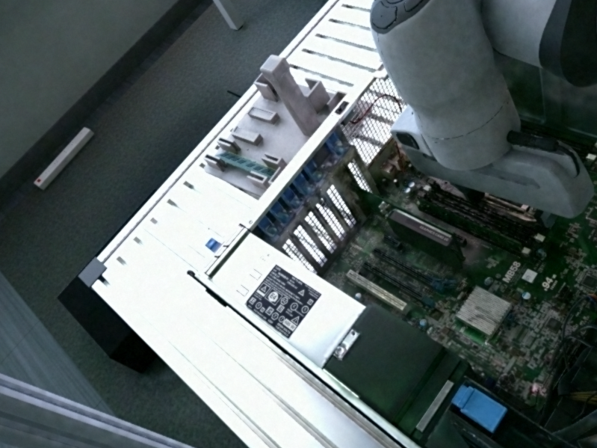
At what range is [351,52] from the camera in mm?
927

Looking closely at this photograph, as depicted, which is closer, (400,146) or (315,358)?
(315,358)

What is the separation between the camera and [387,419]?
418mm

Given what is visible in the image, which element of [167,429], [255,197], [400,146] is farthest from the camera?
[167,429]

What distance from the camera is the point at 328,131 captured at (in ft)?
1.976

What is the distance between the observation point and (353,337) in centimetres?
46.6

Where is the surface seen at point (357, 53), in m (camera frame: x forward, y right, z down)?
(0.919, 0.099, -0.286)

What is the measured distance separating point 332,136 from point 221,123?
0.400 meters

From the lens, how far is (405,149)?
608mm

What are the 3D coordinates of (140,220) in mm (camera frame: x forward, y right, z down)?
(927, -259, -7)

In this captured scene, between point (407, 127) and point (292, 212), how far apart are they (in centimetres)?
15.8

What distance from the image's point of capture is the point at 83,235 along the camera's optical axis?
2250mm

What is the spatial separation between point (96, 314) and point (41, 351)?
0.409 metres

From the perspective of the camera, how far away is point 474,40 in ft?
1.411

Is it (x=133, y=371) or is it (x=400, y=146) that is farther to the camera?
(x=133, y=371)

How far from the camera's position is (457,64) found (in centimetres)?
43.1

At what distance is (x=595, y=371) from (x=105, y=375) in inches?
65.64

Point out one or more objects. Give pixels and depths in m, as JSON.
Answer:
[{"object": "graphics card", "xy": [429, 243], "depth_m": 0.586}]
